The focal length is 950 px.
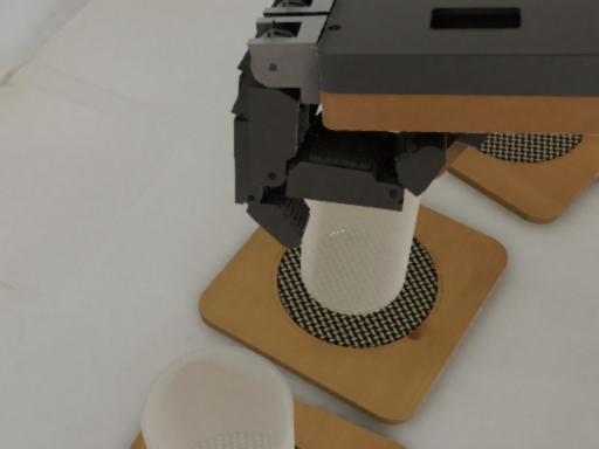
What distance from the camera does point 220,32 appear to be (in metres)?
0.755

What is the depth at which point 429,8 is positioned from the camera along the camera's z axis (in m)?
0.386

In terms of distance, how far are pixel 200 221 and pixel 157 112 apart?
0.110 metres

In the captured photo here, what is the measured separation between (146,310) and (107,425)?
79mm

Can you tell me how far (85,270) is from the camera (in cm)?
61.0

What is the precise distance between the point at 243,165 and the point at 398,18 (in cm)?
13.1

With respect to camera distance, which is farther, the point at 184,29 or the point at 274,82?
the point at 184,29

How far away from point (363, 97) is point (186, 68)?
1.258 ft

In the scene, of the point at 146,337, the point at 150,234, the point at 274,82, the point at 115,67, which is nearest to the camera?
the point at 274,82

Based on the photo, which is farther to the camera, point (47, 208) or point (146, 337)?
point (47, 208)

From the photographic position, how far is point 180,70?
28.65 inches

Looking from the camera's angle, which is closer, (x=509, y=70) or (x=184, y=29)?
(x=509, y=70)

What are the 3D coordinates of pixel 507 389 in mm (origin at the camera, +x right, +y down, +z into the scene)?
(121, 96, 554)

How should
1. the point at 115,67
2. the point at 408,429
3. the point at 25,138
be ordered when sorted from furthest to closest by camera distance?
the point at 115,67 → the point at 25,138 → the point at 408,429

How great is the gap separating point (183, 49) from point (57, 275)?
225mm

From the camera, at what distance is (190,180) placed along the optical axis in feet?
2.157

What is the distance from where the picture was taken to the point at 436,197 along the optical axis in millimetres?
646

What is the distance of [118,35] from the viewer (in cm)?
75.4

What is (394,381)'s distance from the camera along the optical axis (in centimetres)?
54.9

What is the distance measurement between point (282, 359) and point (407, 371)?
2.89 inches

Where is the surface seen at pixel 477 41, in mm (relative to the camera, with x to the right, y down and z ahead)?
(67, -69, 358)

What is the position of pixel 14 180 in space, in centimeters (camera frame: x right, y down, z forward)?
(-19.7, -3.0, 65.9)

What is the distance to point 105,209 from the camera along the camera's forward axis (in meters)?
0.642
